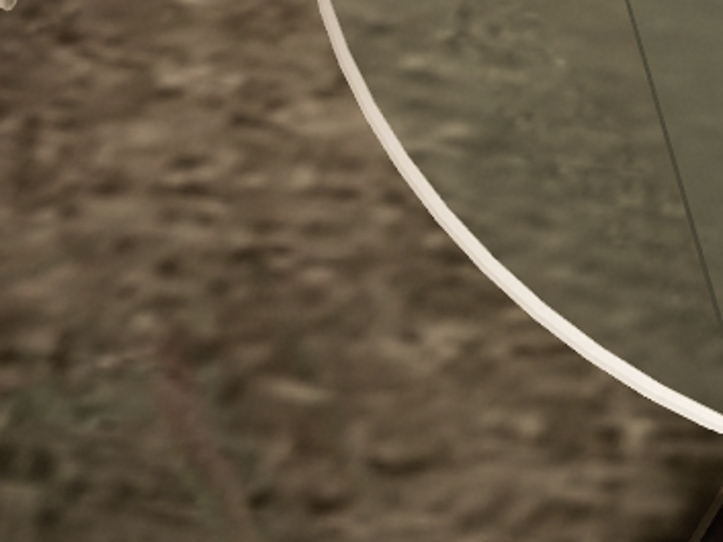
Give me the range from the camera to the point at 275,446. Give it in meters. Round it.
0.18 meters
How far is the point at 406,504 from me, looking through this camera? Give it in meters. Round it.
0.19 meters
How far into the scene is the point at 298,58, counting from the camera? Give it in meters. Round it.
0.21 meters
